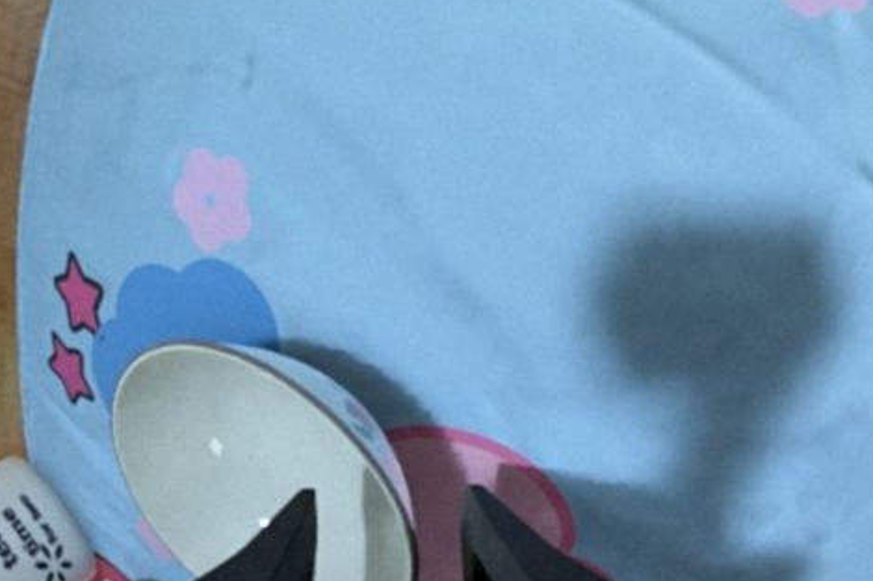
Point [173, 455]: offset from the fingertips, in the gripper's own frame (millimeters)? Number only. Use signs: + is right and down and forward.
-64, 12, 33

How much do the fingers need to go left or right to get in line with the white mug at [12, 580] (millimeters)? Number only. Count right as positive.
-199

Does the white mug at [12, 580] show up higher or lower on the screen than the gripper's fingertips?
lower

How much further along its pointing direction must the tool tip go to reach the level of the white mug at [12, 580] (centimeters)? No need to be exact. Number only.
5

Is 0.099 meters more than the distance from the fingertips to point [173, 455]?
yes

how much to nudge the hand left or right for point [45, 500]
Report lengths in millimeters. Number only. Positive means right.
-194

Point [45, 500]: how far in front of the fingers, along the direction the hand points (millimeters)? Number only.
99

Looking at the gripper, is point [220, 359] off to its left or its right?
left

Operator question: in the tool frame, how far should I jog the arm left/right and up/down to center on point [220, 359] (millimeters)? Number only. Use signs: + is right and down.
-42, -23

